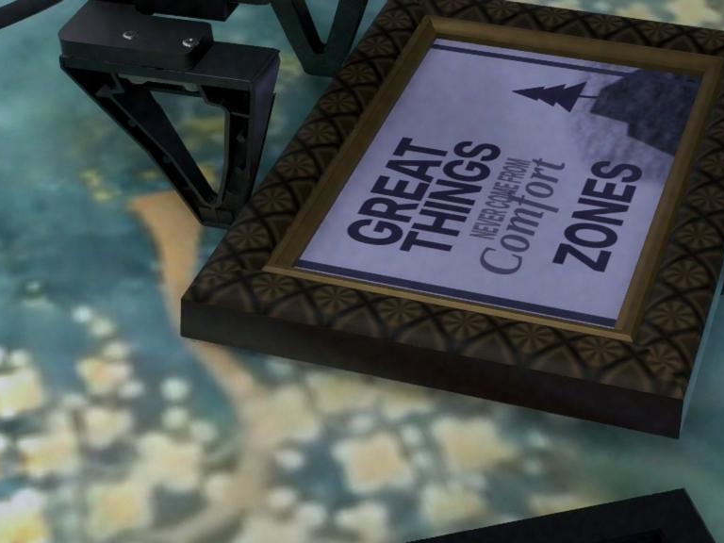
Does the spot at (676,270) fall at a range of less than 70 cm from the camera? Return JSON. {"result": true}
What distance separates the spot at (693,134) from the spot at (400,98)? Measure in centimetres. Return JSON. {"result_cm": 11.0}
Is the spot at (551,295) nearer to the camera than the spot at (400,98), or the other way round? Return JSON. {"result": "spot at (551,295)"}
